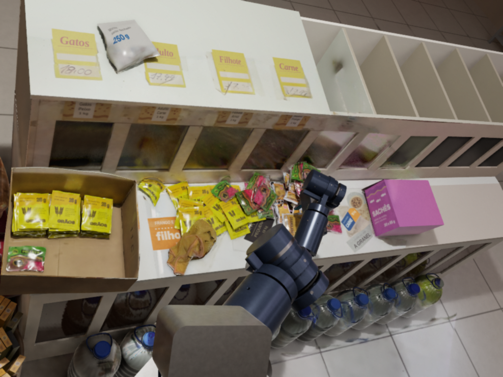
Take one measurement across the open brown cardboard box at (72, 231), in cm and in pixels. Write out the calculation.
True size: about 35.7 cm
Opposite edges: (5, 231), (139, 231)
Size in pixels = 139 - 5 = 134 px
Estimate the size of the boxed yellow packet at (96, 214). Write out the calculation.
True size: about 10.1 cm
Opposite edges: (95, 231), (98, 196)
Size in pixels = sqrt((98 - 95)^2 + (231 - 196)^2) = 35 px
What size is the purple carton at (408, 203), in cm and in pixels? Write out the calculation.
True size: about 27.3 cm
Opposite edges: (370, 216), (434, 196)
Size in pixels = sqrt((434 - 370)^2 + (216 - 196)^2) = 67 px
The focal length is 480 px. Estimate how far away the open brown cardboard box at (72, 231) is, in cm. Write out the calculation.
Depth = focal length * true size / size in pixels = 480 * 35.7 / 134 = 127.9 cm
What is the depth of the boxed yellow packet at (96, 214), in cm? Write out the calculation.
Depth = focal length * true size / size in pixels = 480 * 10.1 / 35 = 138.5 cm
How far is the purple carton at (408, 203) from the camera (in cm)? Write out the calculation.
Depth = focal length * true size / size in pixels = 480 * 27.3 / 67 = 195.6 cm
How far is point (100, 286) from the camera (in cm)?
127.5
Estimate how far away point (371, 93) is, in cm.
192.4
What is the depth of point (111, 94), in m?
1.177
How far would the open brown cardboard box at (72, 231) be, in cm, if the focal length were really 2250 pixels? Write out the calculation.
Depth = focal length * true size / size in pixels = 2250 * 35.7 / 134 = 599.4 cm
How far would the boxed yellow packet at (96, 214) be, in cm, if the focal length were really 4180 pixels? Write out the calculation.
Depth = focal length * true size / size in pixels = 4180 * 10.1 / 35 = 1206.2 cm
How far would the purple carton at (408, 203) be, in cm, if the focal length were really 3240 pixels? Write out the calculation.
Depth = focal length * true size / size in pixels = 3240 * 27.3 / 67 = 1320.2 cm
